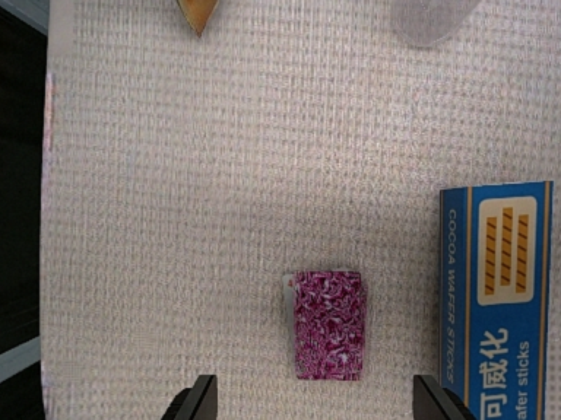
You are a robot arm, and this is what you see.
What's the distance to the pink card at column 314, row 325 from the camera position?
257 mm
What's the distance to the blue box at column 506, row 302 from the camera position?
213 mm
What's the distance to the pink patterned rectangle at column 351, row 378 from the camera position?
261 mm
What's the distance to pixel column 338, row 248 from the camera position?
262 mm
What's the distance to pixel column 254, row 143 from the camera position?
266 mm
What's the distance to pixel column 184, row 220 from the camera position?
273 mm
